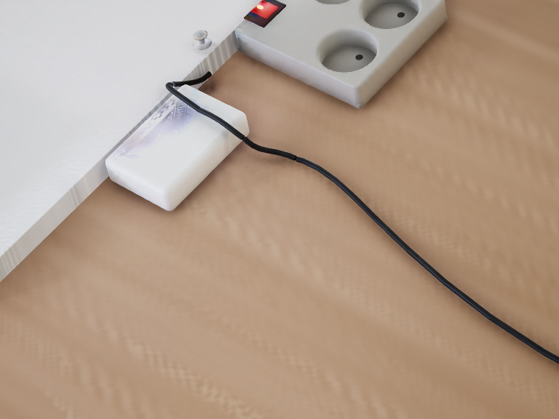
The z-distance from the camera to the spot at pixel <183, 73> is four feet.
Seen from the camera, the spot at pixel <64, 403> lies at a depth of four feet.
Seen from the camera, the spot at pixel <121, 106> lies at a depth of four feet.
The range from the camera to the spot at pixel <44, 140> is four feet.
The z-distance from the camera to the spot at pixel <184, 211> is four feet.
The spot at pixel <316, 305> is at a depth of four feet.
